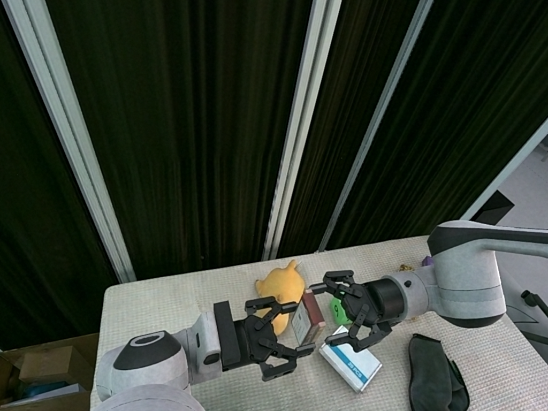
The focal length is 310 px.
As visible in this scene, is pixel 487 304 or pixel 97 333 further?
pixel 97 333

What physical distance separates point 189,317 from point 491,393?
2.651 ft

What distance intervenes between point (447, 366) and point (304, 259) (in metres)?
0.471

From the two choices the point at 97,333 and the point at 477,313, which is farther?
the point at 97,333

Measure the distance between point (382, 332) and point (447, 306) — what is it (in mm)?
121

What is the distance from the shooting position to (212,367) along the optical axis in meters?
0.482

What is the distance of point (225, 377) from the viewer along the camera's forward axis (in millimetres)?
739

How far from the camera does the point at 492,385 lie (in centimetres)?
81.5

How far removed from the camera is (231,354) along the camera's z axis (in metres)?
0.456

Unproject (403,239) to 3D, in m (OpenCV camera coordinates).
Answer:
(0.470, 0.124, 1.128)

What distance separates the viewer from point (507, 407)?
2.563 feet

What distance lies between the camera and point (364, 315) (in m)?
0.550

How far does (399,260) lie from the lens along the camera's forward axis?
1.057 meters

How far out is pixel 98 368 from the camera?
1.489ft

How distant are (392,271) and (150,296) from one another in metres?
0.750

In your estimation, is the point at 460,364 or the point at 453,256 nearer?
the point at 453,256

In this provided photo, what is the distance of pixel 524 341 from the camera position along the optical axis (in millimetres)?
914

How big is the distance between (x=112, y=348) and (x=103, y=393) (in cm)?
34.8

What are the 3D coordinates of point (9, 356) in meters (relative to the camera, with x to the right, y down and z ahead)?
(-0.912, 0.520, 1.071)

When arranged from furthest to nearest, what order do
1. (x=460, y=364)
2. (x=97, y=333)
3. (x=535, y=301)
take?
(x=535, y=301)
(x=97, y=333)
(x=460, y=364)

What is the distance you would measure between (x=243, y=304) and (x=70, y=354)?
0.700 metres

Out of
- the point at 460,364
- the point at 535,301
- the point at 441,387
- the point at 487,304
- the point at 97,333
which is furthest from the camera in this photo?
the point at 535,301

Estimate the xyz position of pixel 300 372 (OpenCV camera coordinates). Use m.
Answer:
(0.066, 0.414, 0.769)
